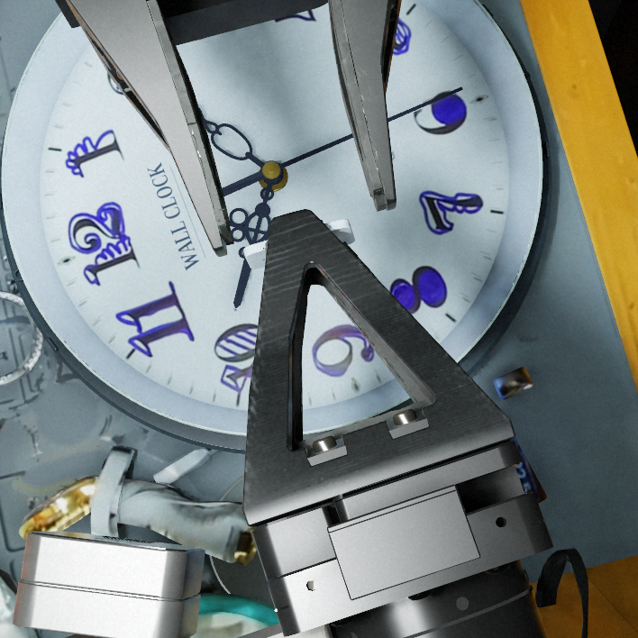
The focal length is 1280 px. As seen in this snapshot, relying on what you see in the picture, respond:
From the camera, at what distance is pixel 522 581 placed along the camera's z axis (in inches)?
12.74

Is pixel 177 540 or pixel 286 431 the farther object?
pixel 177 540

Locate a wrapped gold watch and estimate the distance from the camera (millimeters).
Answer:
[147,507], 532 millimeters

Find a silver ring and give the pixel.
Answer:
[27,365]

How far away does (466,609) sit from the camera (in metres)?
0.31

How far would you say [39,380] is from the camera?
1.866ft

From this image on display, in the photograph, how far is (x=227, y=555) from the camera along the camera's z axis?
53.4 cm

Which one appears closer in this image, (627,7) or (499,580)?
(499,580)

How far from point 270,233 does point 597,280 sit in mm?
270

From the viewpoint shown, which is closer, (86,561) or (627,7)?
(86,561)

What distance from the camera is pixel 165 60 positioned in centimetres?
32.8

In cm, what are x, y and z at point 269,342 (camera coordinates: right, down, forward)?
(-1.3, 0.6, 32.7)

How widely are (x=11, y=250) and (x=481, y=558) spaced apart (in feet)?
1.08

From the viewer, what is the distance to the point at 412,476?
1.000 feet

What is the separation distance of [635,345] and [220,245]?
0.928 feet

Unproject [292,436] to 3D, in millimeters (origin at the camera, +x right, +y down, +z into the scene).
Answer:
(-7, 30, 329)

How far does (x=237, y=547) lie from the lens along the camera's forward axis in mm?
530

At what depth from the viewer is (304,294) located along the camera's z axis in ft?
1.19

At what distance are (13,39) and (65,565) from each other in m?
0.35
